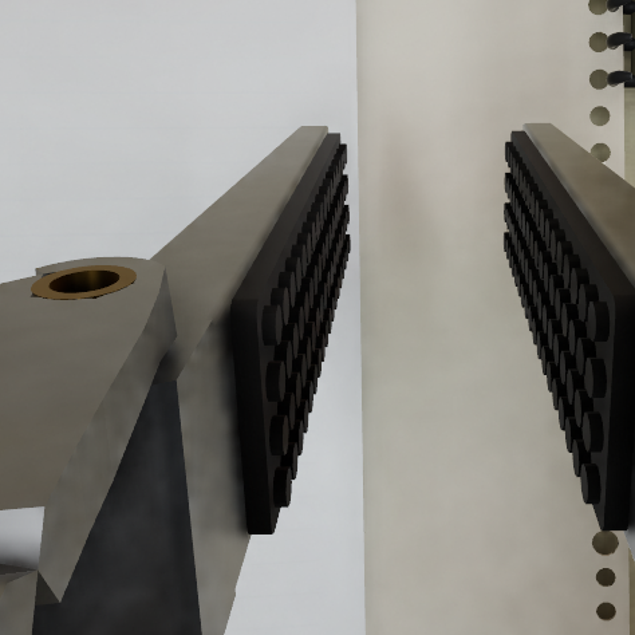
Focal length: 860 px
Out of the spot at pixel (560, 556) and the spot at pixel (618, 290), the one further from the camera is the spot at pixel (560, 556).
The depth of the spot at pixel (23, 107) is 22 centimetres.
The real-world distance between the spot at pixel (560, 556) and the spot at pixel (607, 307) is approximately 19 centimetres.
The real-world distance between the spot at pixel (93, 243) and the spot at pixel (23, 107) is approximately 4 centimetres.
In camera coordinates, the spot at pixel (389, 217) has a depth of 22 centimetres.
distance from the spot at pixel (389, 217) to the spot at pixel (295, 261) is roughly 15 centimetres
